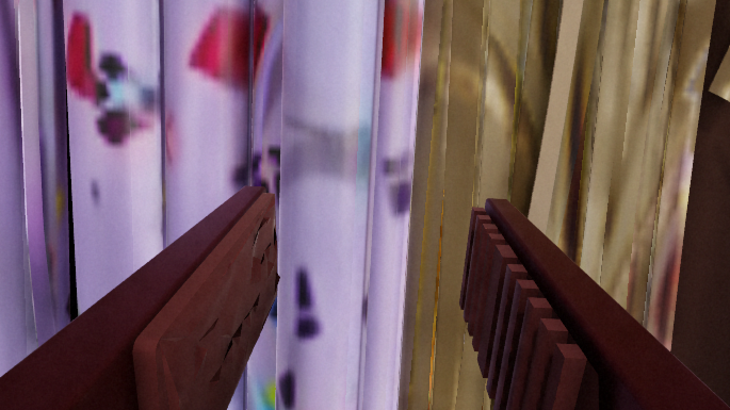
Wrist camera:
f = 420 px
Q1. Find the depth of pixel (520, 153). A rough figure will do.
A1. Around 16 centimeters

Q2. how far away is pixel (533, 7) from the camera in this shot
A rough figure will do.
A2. Around 15 centimeters

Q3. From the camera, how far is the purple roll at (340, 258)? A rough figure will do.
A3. Around 12 centimeters

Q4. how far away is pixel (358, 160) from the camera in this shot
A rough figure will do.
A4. Around 11 centimeters

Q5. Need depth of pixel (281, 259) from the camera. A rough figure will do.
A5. Around 12 centimeters

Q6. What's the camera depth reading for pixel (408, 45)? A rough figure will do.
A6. Around 13 centimeters

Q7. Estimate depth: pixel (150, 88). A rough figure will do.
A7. Around 14 centimeters

